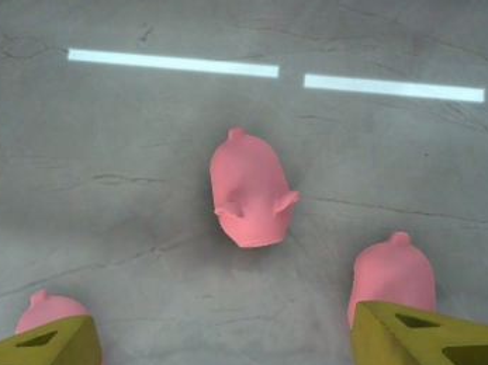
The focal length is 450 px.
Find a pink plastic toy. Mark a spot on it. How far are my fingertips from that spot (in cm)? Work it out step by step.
Where the fingertips would meet: at (224, 326), depth ≈ 9.4 cm
Pink plastic toy: at (256, 193), depth ≈ 17.1 cm
Forward = object depth - fingertip depth = 17.1 - 9.4 = 7.7 cm
Right of the fingertips ≈ 1.6 cm
Down from the fingertips ≈ -3.1 cm
Distance = √(forward² + right² + down²) = √(7.7² + 1.6² + (-3.1)²) = 8.5 cm
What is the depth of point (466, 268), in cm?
18.7
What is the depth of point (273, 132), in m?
0.205
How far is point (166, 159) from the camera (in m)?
0.205
